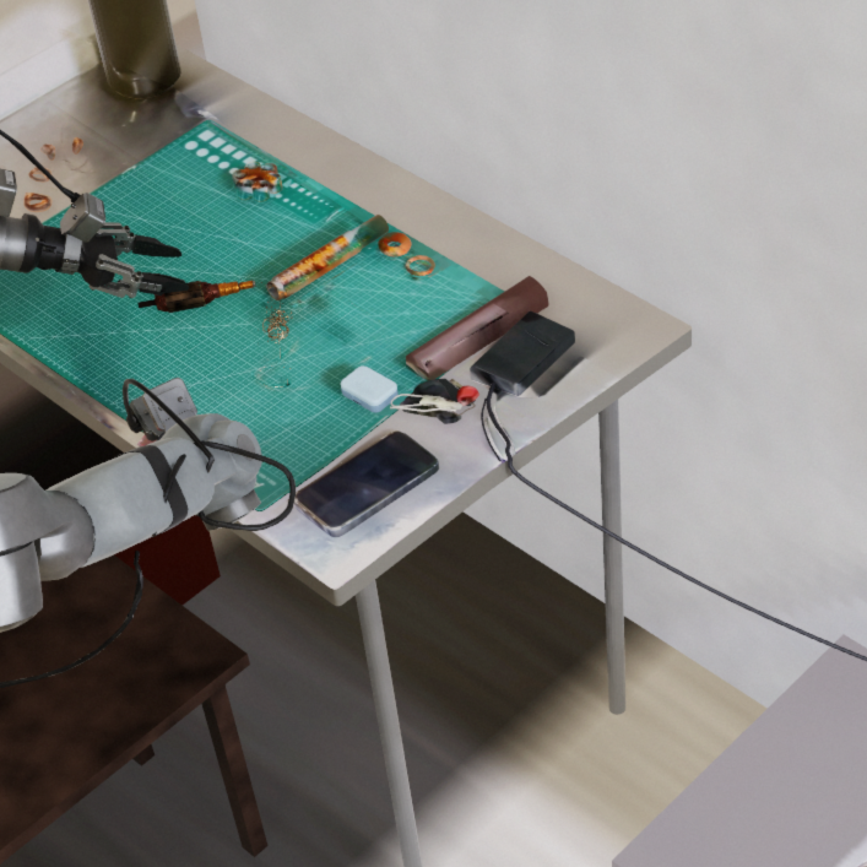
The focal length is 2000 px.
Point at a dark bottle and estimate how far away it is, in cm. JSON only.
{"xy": [135, 66], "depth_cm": 273.4}
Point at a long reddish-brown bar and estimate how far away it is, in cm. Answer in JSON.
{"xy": [434, 357], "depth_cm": 236.1}
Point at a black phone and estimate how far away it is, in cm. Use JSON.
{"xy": [400, 473], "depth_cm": 226.1}
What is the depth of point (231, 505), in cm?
188.2
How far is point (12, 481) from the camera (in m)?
1.572
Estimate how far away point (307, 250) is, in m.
2.543
